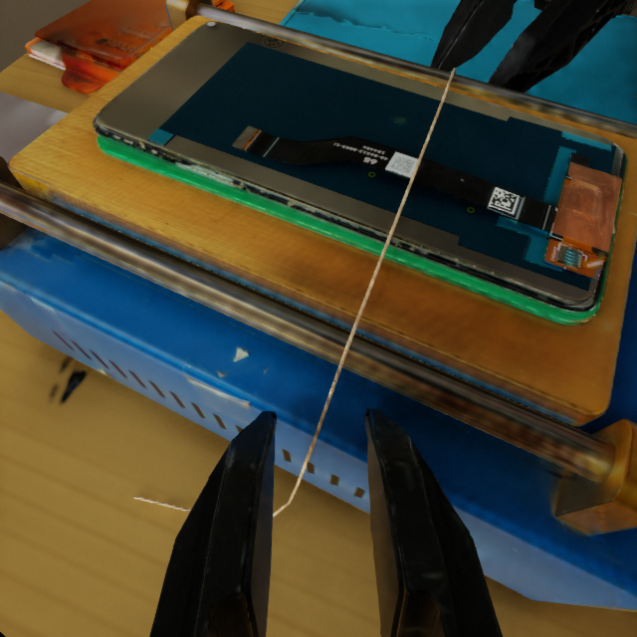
The surface at 483,503 and the phone screen at 305,122: which one is nearer to the camera?
Options: the surface at 483,503 | the phone screen at 305,122
the surface at 483,503
Say the depth of the surface at 34,211.
Options: 0.136 m | 0.238 m | 0.077 m | 0.418 m
0.136 m
Let me know the depth of the surface at 380,156.
Options: 0.231 m | 0.392 m | 0.136 m
0.136 m
Which is further off, the surface at 7,130 or the surface at 610,357?
Options: the surface at 610,357 | the surface at 7,130
the surface at 7,130
How far is the surface at 47,582 from where the picture was taken?
Options: 0.179 m | 0.342 m
0.179 m
How much distance lies between the surface at 294,499 and the phone screen at 305,122, point to point?
Options: 0.077 m | 0.039 m | 0.152 m
0.152 m
Estimate the camera's range to the surface at 294,499.
Options: 0.368 m | 0.196 m
0.196 m
